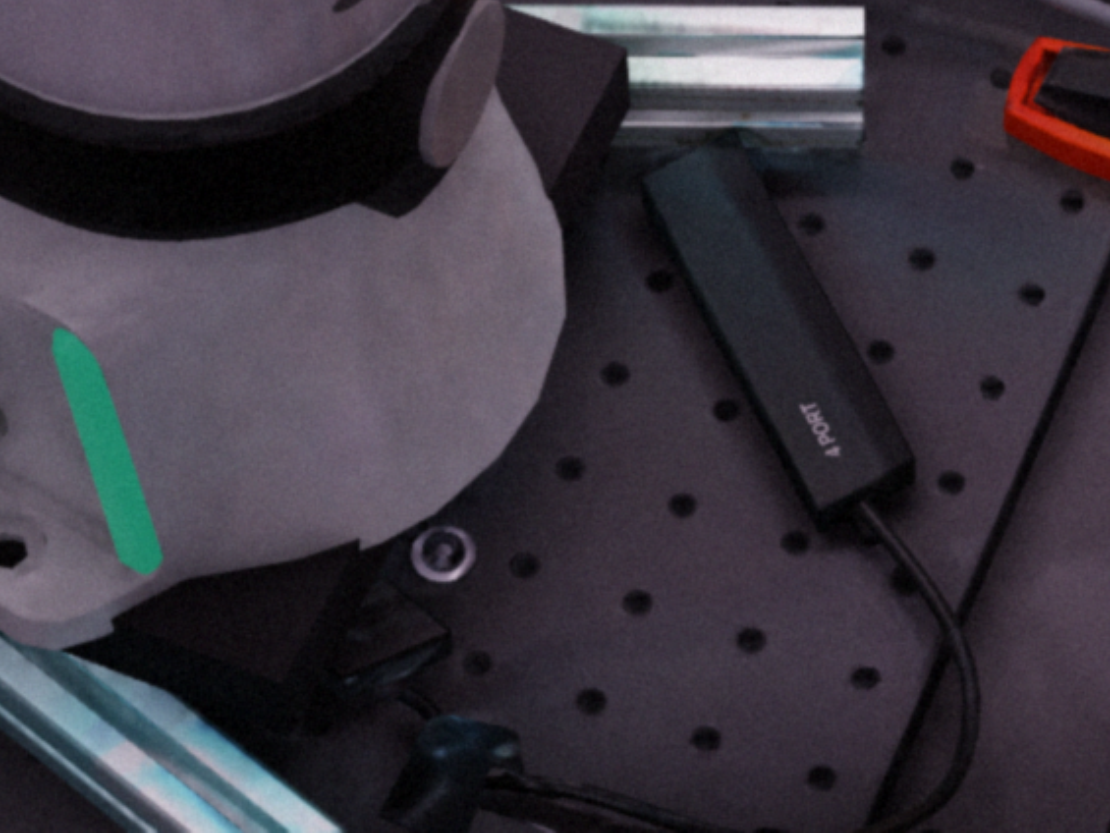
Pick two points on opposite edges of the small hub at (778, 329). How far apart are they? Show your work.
Real size ≈ 2.6 cm
Edges: (725, 359), (830, 302)
Size in pixels = √((830 - 725)² + (359 - 302)²) = 119 px
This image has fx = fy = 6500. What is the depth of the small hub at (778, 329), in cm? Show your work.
Depth = focal length · real size / size in pixels = 6500 · 2.6 / 119 = 142.0 cm
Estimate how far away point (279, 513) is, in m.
1.302
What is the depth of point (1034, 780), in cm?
134.7
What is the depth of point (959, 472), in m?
1.373
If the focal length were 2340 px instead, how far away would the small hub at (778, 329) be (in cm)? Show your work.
Depth = focal length · real size / size in pixels = 2340 · 2.6 / 119 = 51.1 cm
